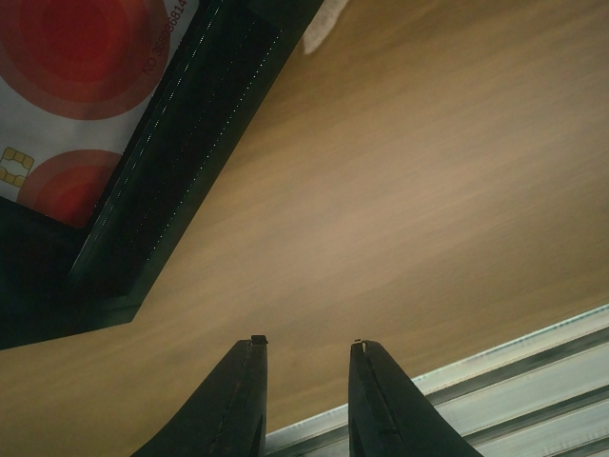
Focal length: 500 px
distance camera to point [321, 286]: 197 mm.
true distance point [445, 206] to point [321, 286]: 56 mm.
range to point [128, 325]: 200 mm.
